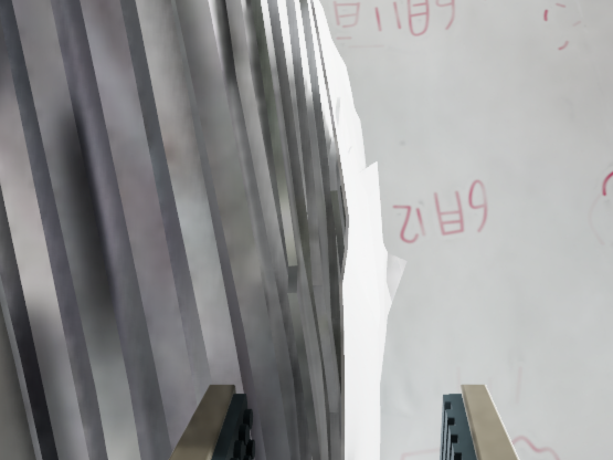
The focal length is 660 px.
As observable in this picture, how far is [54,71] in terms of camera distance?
11.6 centimetres

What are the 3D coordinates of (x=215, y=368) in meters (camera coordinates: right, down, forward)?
(-0.018, 0.028, 0.135)

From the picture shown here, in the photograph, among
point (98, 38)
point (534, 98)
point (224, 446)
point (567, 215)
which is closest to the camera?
point (224, 446)

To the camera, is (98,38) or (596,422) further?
(596,422)

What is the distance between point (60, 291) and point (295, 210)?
1.84 inches

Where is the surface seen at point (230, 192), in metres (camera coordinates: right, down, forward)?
(-0.013, -0.006, 0.117)

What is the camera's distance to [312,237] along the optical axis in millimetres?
132

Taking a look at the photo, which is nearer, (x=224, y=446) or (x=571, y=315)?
(x=224, y=446)

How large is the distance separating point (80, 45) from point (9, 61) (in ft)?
0.04

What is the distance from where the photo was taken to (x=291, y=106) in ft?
0.42

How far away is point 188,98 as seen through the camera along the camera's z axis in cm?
11.7

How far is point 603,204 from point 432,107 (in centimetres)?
17.5

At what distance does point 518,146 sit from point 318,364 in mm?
480

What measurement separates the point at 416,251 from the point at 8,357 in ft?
1.45

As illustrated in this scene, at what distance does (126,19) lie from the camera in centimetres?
11.8

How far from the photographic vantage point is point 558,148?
0.57 m

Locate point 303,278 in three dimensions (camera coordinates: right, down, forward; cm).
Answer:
(-0.1, 1.0, 13.2)

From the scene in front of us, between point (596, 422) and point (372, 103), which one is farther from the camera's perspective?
point (372, 103)

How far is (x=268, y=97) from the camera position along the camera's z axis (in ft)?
0.39

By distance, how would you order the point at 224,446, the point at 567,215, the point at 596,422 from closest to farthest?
the point at 224,446 < the point at 596,422 < the point at 567,215

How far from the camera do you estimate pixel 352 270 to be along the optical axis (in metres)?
0.11

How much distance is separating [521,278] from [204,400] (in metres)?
0.46

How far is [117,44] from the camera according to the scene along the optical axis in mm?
118
